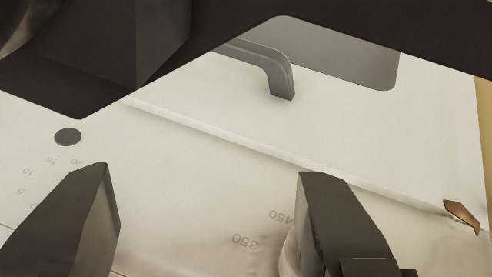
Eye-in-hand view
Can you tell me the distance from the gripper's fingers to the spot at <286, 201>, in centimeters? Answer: 6.4 cm
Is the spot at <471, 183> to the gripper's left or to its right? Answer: Right
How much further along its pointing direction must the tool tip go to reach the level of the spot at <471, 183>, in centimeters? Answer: 6.0 cm
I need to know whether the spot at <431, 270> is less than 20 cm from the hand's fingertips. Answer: Yep
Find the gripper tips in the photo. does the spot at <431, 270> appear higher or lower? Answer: Lower
